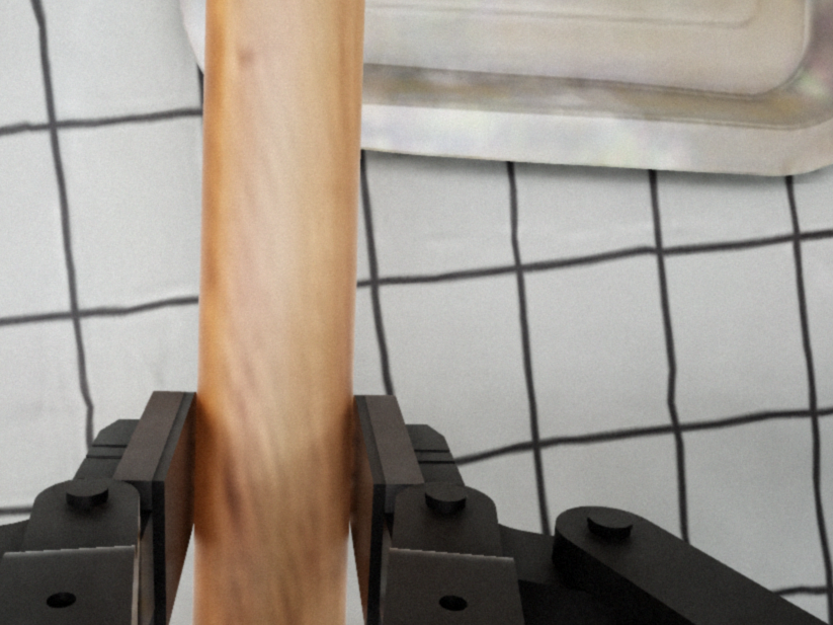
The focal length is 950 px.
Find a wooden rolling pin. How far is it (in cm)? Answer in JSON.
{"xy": [282, 439], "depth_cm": 14.2}
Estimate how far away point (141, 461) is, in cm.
12.5
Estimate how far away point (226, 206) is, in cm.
14.4
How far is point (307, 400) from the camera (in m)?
0.14
